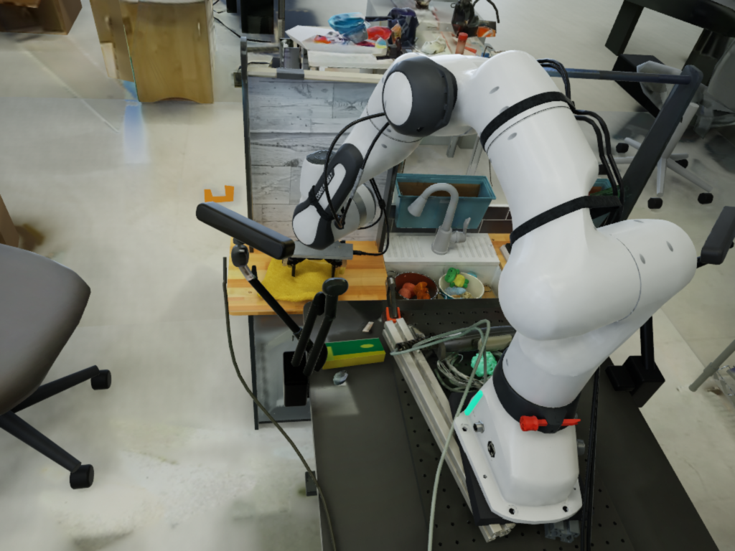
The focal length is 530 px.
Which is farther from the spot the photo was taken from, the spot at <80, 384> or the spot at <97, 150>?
The spot at <97, 150>

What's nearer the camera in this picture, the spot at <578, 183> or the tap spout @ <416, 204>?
The spot at <578, 183>

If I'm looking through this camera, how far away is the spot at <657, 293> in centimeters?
59 centimetres

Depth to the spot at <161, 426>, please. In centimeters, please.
163 centimetres

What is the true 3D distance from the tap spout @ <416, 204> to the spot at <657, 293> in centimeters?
80 centimetres

